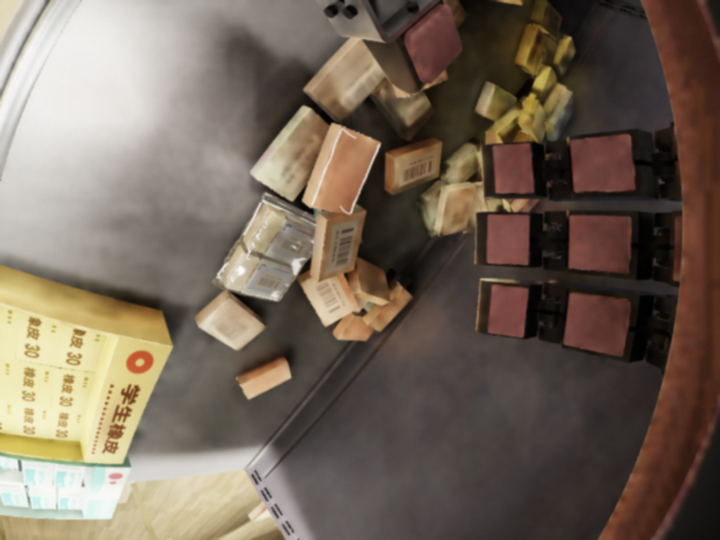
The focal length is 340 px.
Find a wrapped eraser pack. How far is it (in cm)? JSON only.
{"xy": [255, 262], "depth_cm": 16.6}
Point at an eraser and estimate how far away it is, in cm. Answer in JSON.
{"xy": [499, 97], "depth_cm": 21.0}
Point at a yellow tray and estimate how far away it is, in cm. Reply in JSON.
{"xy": [46, 299], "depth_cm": 9.9}
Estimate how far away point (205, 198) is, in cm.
14.2
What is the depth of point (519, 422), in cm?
21.1
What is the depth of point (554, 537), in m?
0.165
